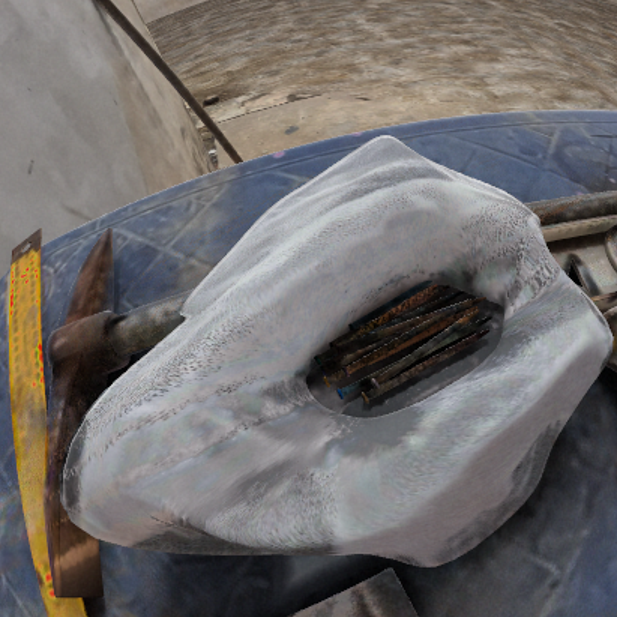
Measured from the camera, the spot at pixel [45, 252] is 0.297 m away.
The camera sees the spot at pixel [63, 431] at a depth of 0.159 m.
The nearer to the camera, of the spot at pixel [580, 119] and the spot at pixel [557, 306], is the spot at pixel [557, 306].
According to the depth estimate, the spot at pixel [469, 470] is 0.100 m from the camera.
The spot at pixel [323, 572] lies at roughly 0.134 m from the camera.
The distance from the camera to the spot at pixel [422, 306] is 0.156 m.
